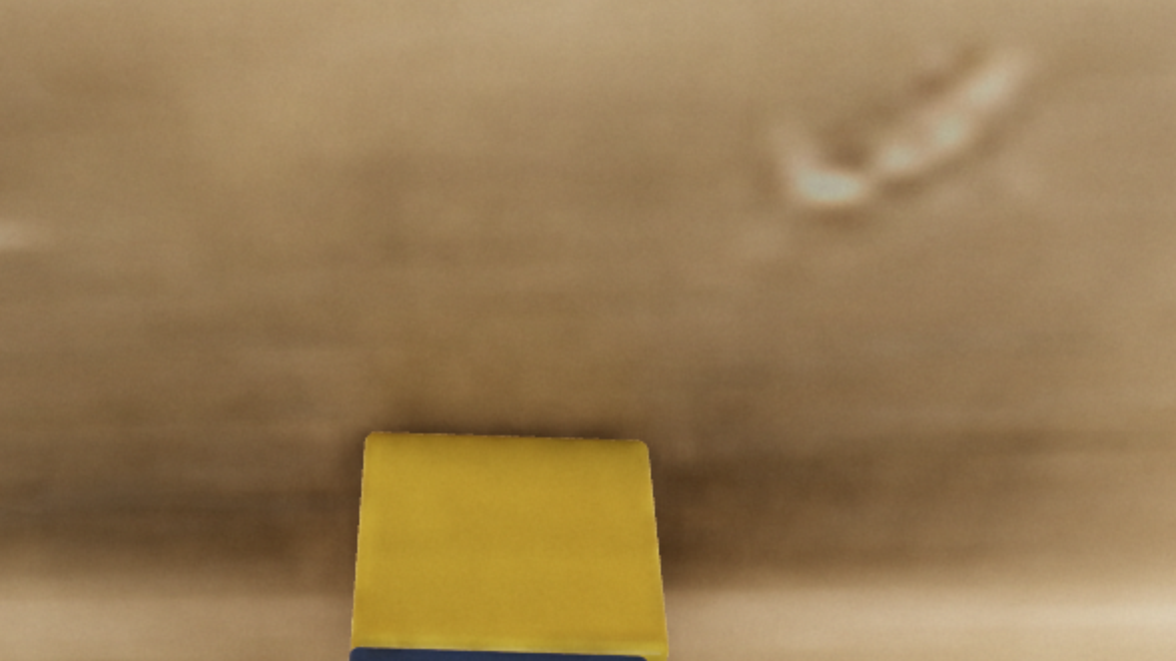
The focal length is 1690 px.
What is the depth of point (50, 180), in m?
0.143
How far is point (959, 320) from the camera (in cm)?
15.3
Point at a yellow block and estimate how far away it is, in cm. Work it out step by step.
Pixel: (430, 576)
Opposite edges: (357, 559), (662, 581)
Size in pixels = √((662 - 357)² + (581 - 559)²) = 306 px
Actual size ≈ 2.7 cm
Distance from the camera = focal length × actual size / size in pixels = 1690 × 2.7 / 306 = 14.9 cm
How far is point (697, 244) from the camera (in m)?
0.147
